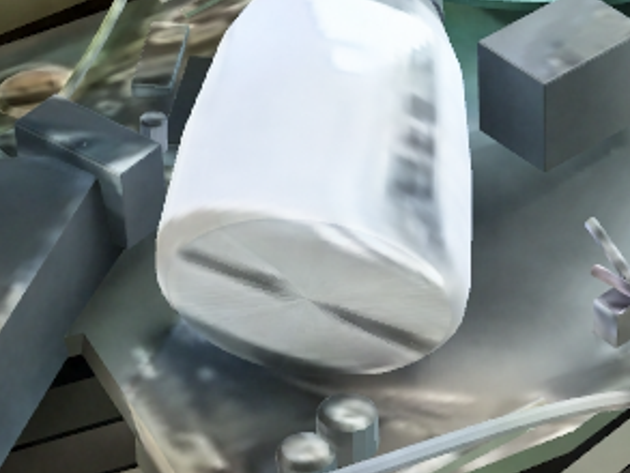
### Tell me if pixel (x=626, y=41) is beyond 10 inches from the camera.
Yes.

### depth of pixel (x=278, y=198)
22 inches.

### What depth would a depth sensor at the camera report for pixel (x=41, y=411)?
24 inches.

### Tell me if pixel (x=381, y=136) is nearer to the camera than 50 inches.
Yes.

### Give me the depth of pixel (x=31, y=218).
24 inches.

### Checking: how far is pixel (x=364, y=267) from my camera right now?
23 inches.

### What depth would a depth sensor at the camera report for pixel (x=7, y=381)?
23 inches.

